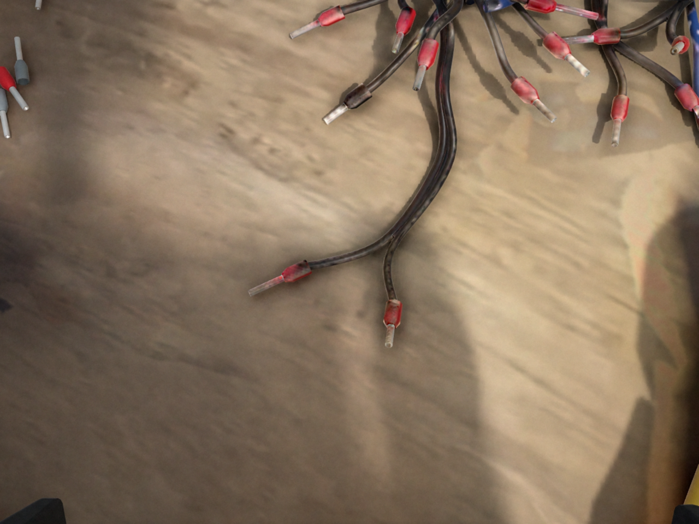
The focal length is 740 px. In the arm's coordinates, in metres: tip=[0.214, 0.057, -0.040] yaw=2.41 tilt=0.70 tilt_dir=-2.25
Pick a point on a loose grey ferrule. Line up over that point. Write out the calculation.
Loose grey ferrule: pixel (23, 75)
Where the gripper would land: (373, 520)
Offset right in the image ~ -0.096 m
Offset up in the image ~ 0.113 m
Image right, in the arm's axes = (cos(yaw), sin(yaw)) = (cos(2.41), sin(2.41)) = (-0.744, 0.668)
Image up, in the arm's axes = (-sin(yaw), cos(yaw)) = (-0.668, -0.744)
Move = offset right * image right + offset up * image up = -0.096 * (-0.744, 0.668) + 0.113 * (-0.668, -0.744) = (-0.004, -0.148) m
New position = tip + move = (0.214, 0.057) + (-0.004, -0.148) = (0.210, -0.091) m
Length of the move = sqrt((-0.004)**2 + (-0.148)**2) = 0.148 m
Lined up to begin with (within 0.02 m)? 0.148 >= 0.02, so no
